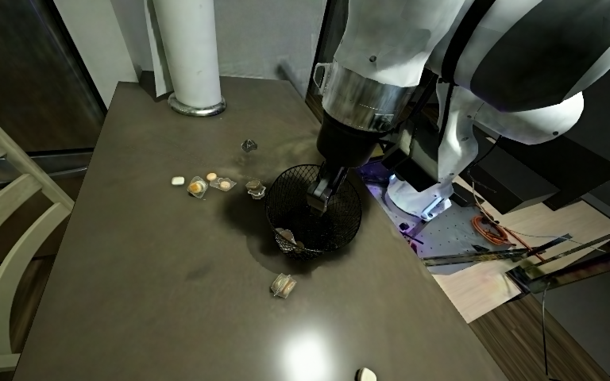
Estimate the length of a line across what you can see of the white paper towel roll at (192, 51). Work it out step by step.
True span: about 17.1 cm
Endpoints: (151, 55), (216, 50)
Apparent span = sqrt((216 - 151)^2 + (55 - 50)^2) = 65 px
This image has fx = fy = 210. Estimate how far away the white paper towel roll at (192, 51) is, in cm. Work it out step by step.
Depth = focal length * true span / apparent span = 210 * 17.1 / 65 = 55.2 cm
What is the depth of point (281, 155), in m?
0.612
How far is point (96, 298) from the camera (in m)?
0.303
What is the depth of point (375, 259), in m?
0.443
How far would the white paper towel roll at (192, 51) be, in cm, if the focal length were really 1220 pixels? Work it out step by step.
Depth = focal length * true span / apparent span = 1220 * 17.1 / 65 = 321.0 cm
